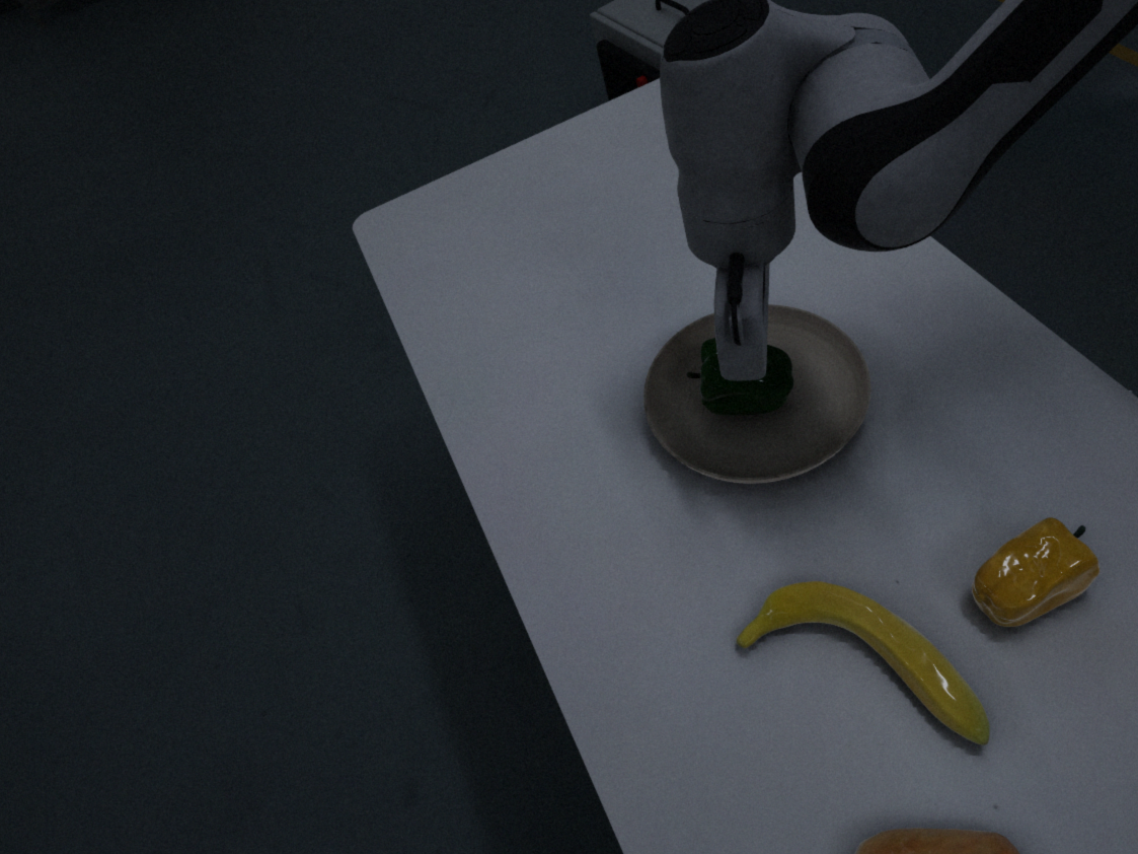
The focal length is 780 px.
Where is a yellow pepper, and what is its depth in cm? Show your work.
Pixel: (1046, 547)
Edges: (975, 602), (1086, 544)
Size in the image = √((1086 − 975)² + (602 − 544)²) = 125 px
Real size ≈ 9.3 cm
Depth = focal length × real size / size in the image = 780 × 9.3 / 125 = 58.0 cm
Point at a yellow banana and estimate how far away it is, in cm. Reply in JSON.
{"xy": [925, 666], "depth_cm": 59.0}
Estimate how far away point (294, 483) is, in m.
1.910
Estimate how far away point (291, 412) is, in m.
2.061
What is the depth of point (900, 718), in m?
0.603
